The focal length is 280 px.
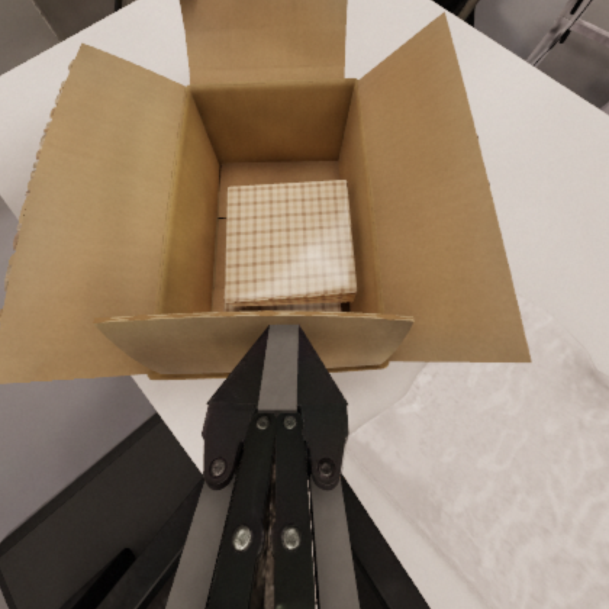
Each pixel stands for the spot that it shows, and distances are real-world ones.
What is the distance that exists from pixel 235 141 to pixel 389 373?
271 millimetres

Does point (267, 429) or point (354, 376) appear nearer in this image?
point (267, 429)

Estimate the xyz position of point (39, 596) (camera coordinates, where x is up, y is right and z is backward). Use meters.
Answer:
(-0.653, -0.617, -0.769)

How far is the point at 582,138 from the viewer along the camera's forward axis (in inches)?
12.18

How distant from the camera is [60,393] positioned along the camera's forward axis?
1.060 m

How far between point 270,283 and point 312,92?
6.44 inches

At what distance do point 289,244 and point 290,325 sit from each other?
0.118 m

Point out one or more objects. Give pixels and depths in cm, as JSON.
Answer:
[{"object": "beige plaid box", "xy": [286, 238], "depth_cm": 22.2}, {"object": "clear bubble wrap", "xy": [576, 477], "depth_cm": 25.9}, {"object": "brown cardboard box", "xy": [70, 274], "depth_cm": 15.2}]

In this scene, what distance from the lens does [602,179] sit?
0.993 feet

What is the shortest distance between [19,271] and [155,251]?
63 millimetres

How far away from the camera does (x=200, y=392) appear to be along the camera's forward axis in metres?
0.270

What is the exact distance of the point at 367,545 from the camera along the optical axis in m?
0.075

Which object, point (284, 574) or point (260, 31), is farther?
point (260, 31)

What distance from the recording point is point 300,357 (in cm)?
10.8

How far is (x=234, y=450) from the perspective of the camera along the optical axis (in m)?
0.085

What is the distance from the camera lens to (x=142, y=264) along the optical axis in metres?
0.172

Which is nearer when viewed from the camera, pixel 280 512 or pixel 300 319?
pixel 280 512

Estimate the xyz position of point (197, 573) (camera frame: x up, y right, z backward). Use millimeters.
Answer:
(-56, -23, -71)
